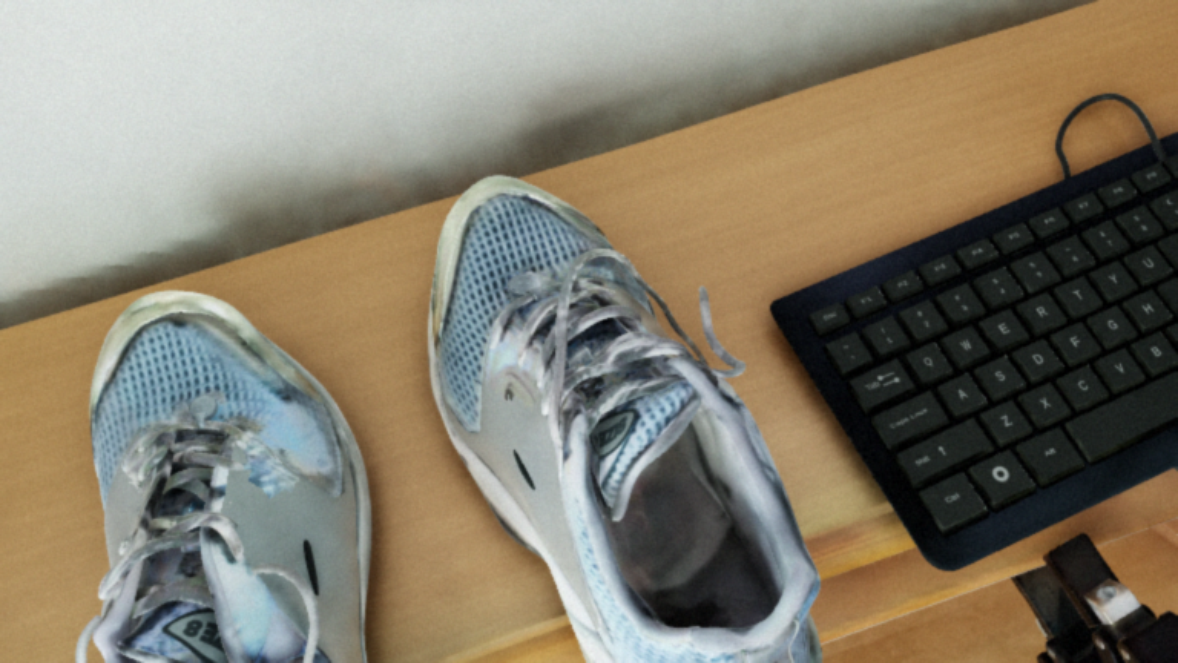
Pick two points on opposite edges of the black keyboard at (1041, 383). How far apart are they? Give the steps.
Physical size ≈ 14.1 cm
Edge pixels: (972, 218), (1092, 506)
Size in the image = √((1092 − 972)² + (506 − 218)²) = 312 px
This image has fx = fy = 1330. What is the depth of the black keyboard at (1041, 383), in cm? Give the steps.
Distance = focal length × physical size / size in the image = 1330 × 14.1 / 312 = 60.1 cm
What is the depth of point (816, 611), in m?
0.593
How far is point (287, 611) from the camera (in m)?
0.460
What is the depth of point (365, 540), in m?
0.548
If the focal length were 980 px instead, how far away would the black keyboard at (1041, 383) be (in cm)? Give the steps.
Distance = focal length × physical size / size in the image = 980 × 14.1 / 312 = 44.3 cm
